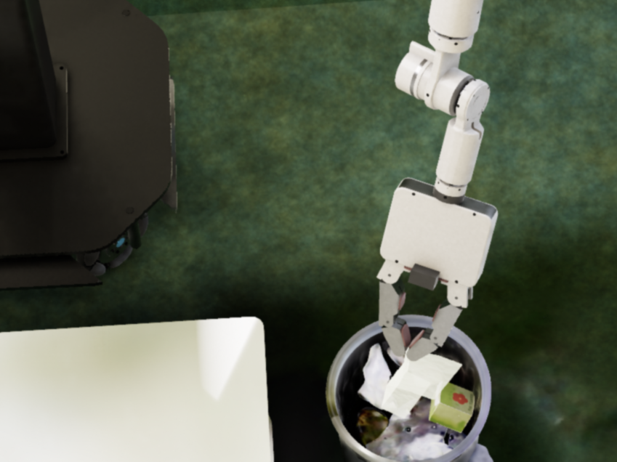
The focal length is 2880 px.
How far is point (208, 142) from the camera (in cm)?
507.1
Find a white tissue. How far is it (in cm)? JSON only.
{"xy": [378, 386], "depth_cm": 461.9}
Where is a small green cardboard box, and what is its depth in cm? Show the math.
Location: (451, 408)
Opposite edges: (444, 426), (459, 387)
Span in the image = √((459 − 444)² + (426 − 387)²) = 42 px
Physical span ≈ 7.0 cm
Distance from the camera = focal length × physical span / span in the image = 2880 × 7.0 / 42 = 480.0 cm
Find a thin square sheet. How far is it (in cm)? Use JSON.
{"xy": [430, 381], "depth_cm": 453.5}
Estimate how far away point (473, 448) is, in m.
4.63
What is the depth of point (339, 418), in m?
4.54
